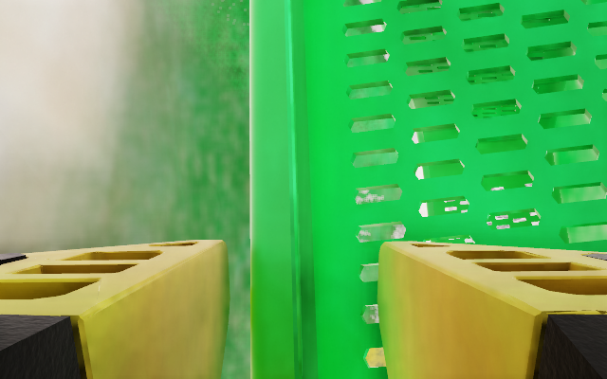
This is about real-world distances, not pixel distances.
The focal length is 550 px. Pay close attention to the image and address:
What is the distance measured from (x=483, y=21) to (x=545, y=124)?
0.994 feet

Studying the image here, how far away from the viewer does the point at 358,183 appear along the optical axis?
109mm

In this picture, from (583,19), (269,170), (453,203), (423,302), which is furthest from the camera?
(453,203)

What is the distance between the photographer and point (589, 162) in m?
0.102

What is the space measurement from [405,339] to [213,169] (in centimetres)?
8.6

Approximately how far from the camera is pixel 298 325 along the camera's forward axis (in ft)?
0.266

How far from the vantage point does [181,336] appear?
0.061 meters

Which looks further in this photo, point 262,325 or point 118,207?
point 118,207

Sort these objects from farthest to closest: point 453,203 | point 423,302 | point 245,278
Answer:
point 453,203 > point 245,278 > point 423,302

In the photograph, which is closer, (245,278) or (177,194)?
(177,194)

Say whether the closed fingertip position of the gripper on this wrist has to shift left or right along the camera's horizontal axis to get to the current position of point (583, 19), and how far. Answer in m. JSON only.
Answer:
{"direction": "right", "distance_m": 0.056}

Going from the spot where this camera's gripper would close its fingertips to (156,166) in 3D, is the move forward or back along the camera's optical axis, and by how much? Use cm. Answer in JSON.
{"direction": "forward", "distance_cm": 2.5}

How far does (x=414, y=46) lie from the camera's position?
0.116 m

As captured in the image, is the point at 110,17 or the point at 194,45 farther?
the point at 194,45

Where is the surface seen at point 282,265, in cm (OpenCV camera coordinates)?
(-0.3, 1.2, 8.4)

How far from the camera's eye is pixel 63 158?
98 millimetres

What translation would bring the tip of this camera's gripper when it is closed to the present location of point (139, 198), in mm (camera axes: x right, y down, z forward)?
(-36, -13, 19)

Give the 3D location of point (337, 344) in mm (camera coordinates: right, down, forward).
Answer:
(6, 28, 100)

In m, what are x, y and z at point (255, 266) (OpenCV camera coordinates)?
(-0.008, 0.012, 0.087)

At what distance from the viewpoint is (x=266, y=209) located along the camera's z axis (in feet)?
0.290

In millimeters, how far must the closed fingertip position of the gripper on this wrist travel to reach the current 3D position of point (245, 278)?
71

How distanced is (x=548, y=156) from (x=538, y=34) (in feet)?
1.061

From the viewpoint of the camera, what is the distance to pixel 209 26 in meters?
0.143

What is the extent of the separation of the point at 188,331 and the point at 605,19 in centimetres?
10.0

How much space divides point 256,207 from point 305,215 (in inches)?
0.79

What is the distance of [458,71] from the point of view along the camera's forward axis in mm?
112

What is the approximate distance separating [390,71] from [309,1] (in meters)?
0.026
